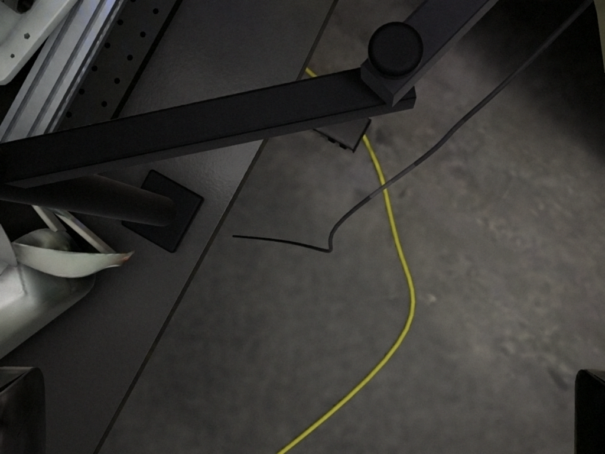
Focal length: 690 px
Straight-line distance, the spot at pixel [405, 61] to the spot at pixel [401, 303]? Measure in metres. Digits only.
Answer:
1.19
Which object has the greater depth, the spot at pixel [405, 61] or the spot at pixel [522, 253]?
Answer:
spot at pixel [522, 253]
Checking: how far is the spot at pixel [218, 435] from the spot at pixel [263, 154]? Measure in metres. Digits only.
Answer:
0.59
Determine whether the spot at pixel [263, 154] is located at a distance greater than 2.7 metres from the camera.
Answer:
No
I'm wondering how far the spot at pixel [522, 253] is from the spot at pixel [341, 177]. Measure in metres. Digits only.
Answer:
0.40
